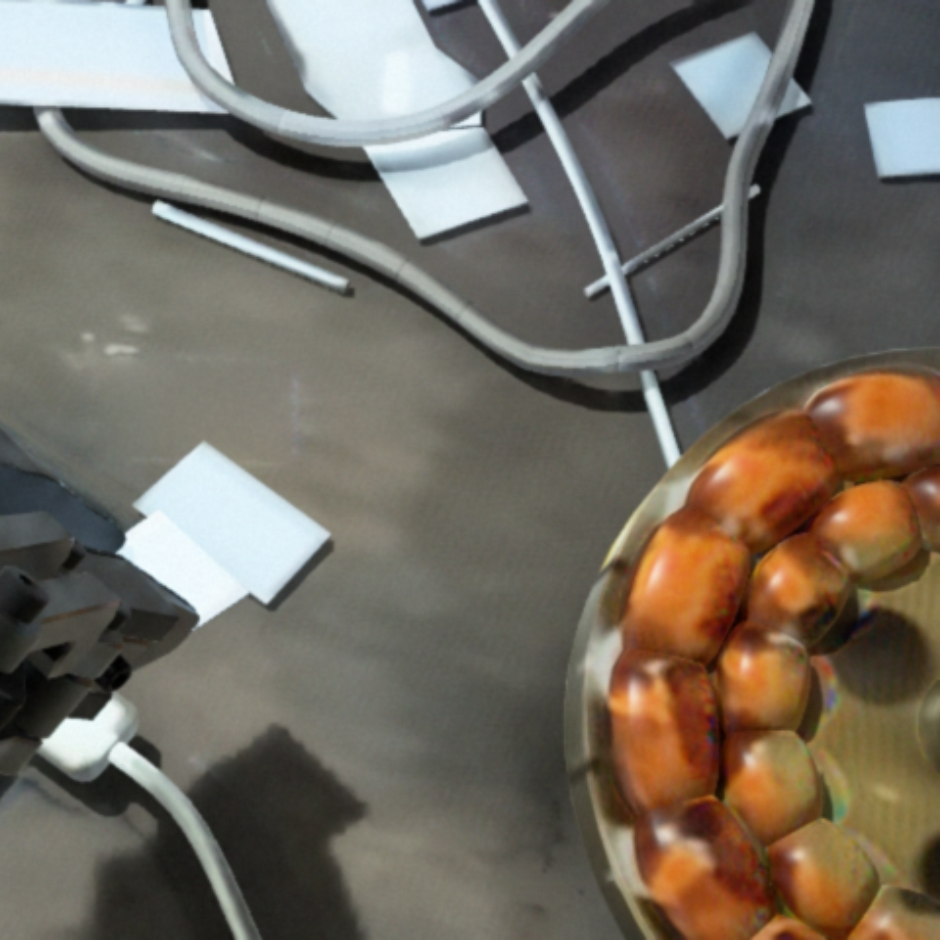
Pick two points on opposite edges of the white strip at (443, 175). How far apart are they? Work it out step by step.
Real span: about 2.3 cm
Endpoints: (391, 193), (500, 157)
Apparent span = sqrt((500 - 391)^2 + (193 - 157)^2) = 115 px
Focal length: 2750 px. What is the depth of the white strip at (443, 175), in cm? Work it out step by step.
Distance from the camera = focal length * real span / apparent span = 2750 * 2.3 / 115 = 55.0 cm
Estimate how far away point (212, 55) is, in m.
0.539
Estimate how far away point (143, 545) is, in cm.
43.3
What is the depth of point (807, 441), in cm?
44.3
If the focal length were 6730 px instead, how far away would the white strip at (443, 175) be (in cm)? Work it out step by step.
Distance from the camera = focal length * real span / apparent span = 6730 * 2.3 / 115 = 134.6 cm
